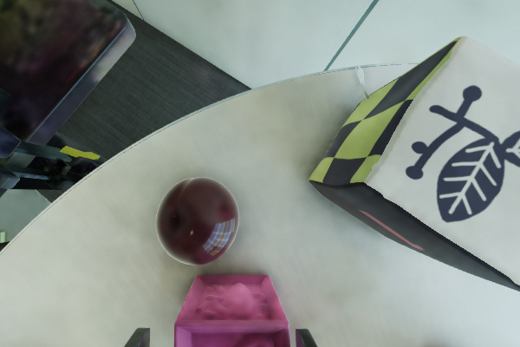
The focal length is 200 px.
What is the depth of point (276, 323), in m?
0.10
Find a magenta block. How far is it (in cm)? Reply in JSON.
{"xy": [233, 335], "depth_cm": 9.8}
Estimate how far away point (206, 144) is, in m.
0.16
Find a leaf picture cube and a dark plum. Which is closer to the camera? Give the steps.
Leaf picture cube: pixel (414, 140), depth ≈ 8.0 cm
Dark plum: pixel (193, 212), depth ≈ 10.5 cm
Compare the depths: 8.0 < 10.5
Answer: leaf picture cube
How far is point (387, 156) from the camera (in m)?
0.08
